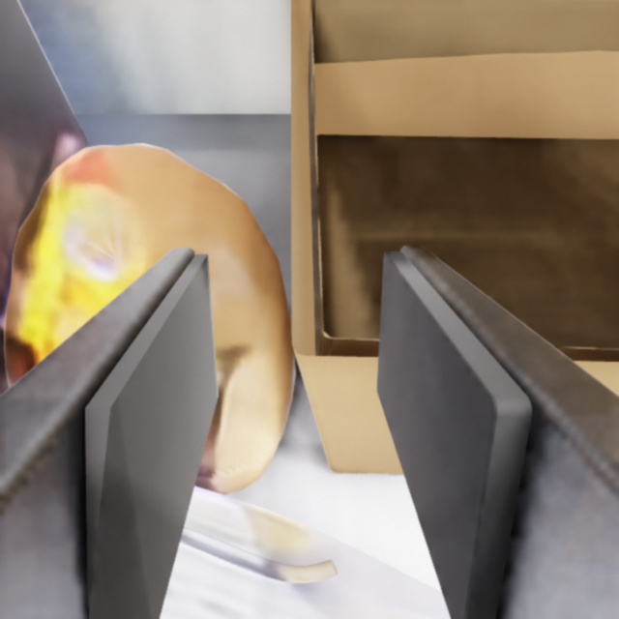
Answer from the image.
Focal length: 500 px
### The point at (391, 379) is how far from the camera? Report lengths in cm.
about 8.3 cm

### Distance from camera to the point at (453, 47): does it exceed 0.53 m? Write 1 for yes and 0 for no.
0

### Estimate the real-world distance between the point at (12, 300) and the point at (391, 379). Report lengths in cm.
about 13.7 cm

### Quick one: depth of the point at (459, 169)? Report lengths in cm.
about 25.7 cm

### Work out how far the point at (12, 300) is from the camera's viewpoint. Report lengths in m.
about 0.162 m

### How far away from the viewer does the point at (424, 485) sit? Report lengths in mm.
about 63 mm

